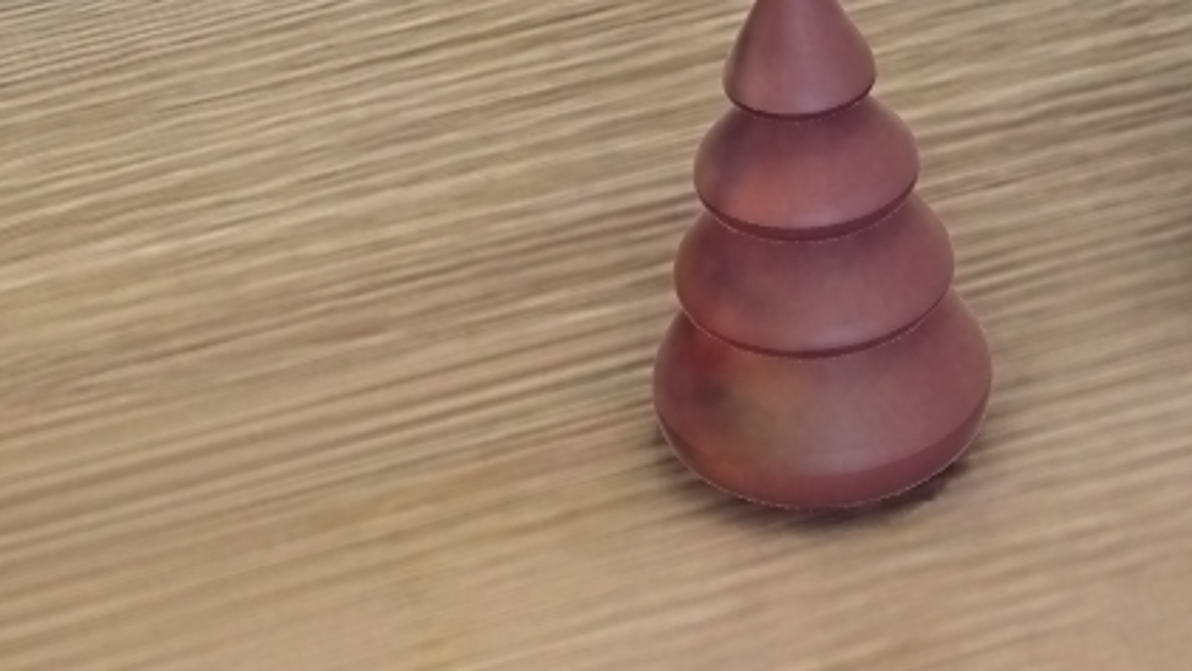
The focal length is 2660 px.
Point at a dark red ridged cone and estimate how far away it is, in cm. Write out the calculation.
Pixel: (811, 278)
Edges: (796, 509), (877, 99)
Apparent span = √((877 - 796)² + (509 - 99)²) = 418 px
Physical span ≈ 4.0 cm
Distance = focal length · physical span / apparent span = 2660 · 4.0 / 418 = 25.5 cm
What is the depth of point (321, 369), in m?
0.290
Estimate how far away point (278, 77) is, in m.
0.336
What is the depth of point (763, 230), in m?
0.247
